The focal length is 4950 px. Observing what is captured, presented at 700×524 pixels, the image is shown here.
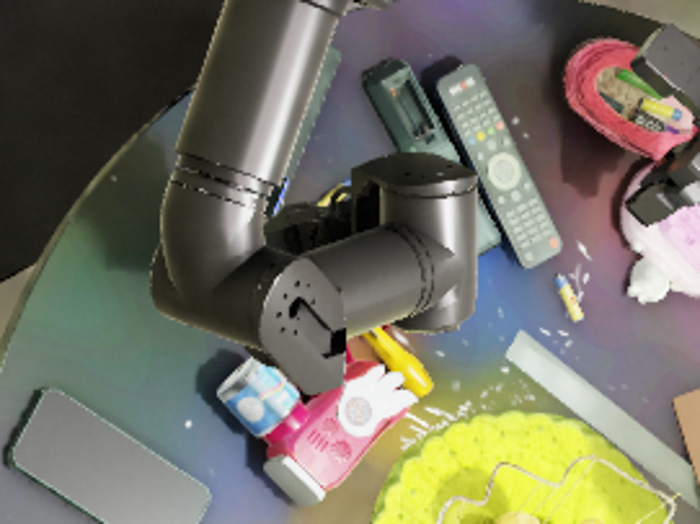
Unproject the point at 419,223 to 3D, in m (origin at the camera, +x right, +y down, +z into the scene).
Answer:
(0.055, -0.031, 3.920)

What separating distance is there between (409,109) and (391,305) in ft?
1.797

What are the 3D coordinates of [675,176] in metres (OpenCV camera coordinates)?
(0.282, -0.074, 4.280)

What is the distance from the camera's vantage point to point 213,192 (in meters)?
3.700

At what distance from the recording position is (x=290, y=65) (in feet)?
12.148

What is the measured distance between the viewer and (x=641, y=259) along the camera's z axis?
14.702 ft

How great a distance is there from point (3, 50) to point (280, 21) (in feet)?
3.446

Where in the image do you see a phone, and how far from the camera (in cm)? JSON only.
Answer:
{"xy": [153, 507], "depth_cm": 422.9}

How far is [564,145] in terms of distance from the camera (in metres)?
4.478

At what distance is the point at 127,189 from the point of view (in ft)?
14.047

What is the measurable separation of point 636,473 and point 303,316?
77.4cm

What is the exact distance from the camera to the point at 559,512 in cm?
440.8

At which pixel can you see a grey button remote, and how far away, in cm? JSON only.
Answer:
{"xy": [520, 223], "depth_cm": 442.2}

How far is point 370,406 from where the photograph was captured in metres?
4.284

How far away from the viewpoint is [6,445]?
419.2cm
